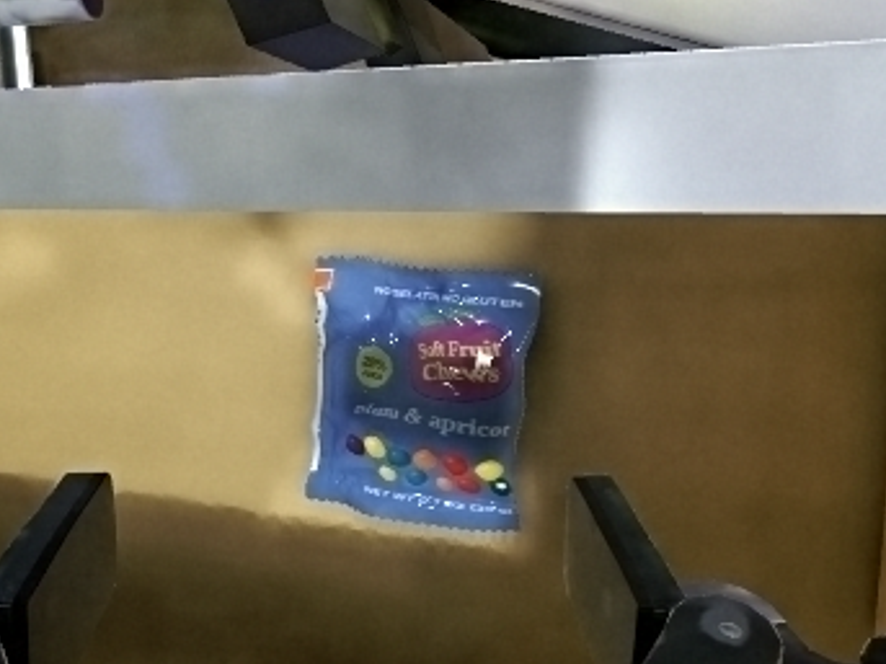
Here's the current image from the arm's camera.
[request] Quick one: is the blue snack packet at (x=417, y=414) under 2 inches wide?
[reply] No.
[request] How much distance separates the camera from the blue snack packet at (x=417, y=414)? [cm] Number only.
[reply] 24.0
